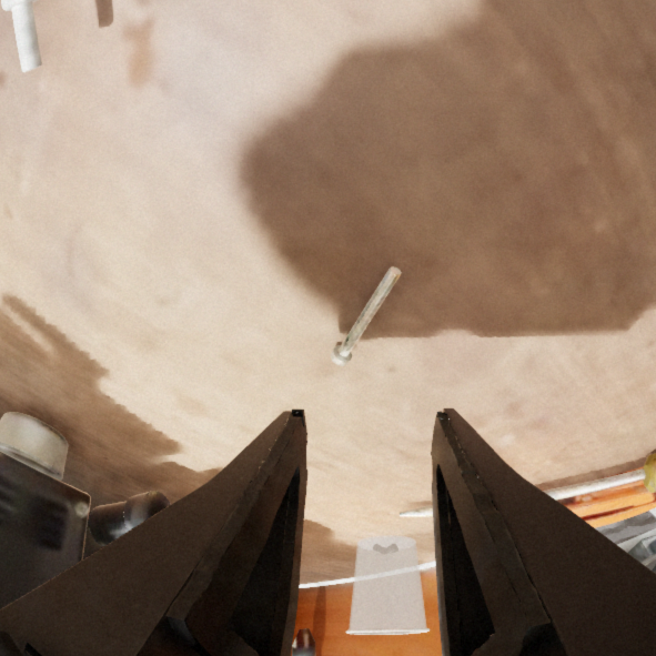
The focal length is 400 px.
Which one is less deep in the scene, the loose screw at 342,360 or the spot at pixel 18,426?
The nearer one is the loose screw at 342,360.
Find the difference in distance from the camera, the spot at pixel 293,490 versus the spot at pixel 107,605.
Estimated 0.054 m.
Does the camera see the spot at pixel 26,421 at a greater distance than the spot at pixel 27,500?
yes
What distance is there between the loose screw at 342,360 and the spot at pixel 107,605?
Just about 0.095 m.
Between the spot at pixel 0,578 and the spot at pixel 482,477, which is further from where the shot was taken?
I think the spot at pixel 0,578.
